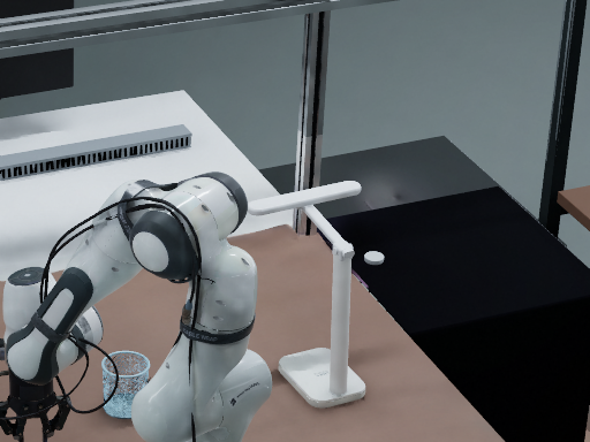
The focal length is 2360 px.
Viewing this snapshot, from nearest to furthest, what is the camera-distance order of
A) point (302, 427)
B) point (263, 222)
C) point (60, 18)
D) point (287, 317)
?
point (60, 18)
point (302, 427)
point (287, 317)
point (263, 222)

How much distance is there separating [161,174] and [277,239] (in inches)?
15.62

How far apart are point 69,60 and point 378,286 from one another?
2.939 ft

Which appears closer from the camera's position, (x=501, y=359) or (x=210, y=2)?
(x=210, y=2)

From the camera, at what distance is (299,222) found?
4994 millimetres

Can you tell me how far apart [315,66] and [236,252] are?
122.2 centimetres

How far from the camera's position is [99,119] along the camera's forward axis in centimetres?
548.0

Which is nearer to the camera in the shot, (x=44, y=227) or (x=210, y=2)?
(x=210, y=2)

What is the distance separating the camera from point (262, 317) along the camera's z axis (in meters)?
4.737

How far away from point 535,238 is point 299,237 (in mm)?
553

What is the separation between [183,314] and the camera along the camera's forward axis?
363.2 centimetres

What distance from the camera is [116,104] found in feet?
18.212

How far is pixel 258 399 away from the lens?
3842 millimetres

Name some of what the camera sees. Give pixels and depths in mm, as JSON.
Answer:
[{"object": "white desk lamp", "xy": [318, 373], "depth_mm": 4532}, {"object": "blue cup", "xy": [116, 408], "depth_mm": 4424}]

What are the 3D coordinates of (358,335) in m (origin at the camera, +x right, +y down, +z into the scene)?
(0.127, 0.228, 4.696)

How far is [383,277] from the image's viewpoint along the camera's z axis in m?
5.013

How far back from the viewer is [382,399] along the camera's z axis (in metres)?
4.499

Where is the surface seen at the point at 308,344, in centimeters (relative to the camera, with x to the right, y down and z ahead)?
(2.6, 24.4, 465.6)
